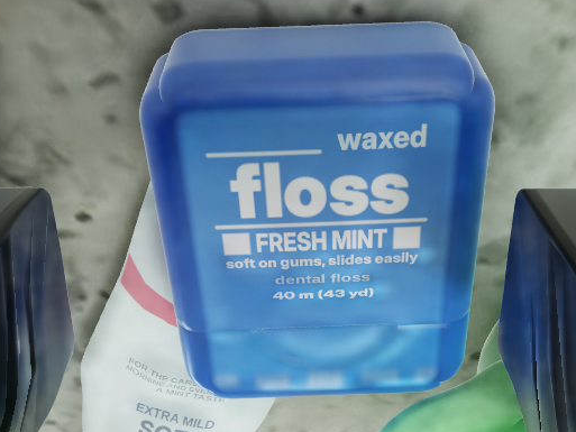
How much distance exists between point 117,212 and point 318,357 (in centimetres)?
4.0

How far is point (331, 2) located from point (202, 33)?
0.64 inches

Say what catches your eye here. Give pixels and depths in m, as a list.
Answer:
- blue floss pack [258,180]: 0.084 m

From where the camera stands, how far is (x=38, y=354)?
7.6 centimetres

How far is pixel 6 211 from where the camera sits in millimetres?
72

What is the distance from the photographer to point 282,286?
0.093 meters

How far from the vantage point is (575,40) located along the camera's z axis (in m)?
0.092

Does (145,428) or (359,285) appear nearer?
(359,285)

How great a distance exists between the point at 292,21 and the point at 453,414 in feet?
0.195

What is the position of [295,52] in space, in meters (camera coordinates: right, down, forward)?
(0.001, -0.018, 0.082)

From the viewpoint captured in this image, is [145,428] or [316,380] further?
[145,428]

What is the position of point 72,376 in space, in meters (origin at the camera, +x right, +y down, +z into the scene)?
(-0.044, 0.033, 0.150)

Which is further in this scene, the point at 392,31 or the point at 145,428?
the point at 145,428

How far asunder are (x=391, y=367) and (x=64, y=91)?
0.192ft

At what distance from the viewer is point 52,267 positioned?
0.266 ft

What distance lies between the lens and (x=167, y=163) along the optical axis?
0.084 m

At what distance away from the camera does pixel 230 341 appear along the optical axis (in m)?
0.099

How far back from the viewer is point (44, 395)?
7.7cm
